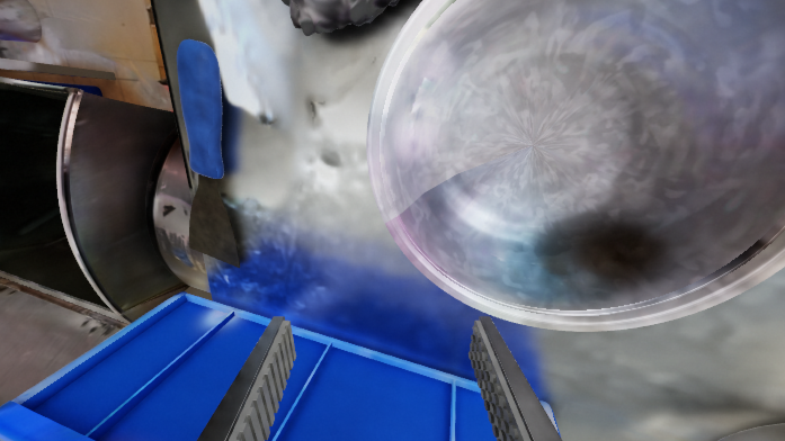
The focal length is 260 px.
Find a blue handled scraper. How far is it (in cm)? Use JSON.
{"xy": [198, 96], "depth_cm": 19.4}
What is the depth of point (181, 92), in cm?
19.8
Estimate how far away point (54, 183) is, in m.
0.55
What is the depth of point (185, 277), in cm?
41.3
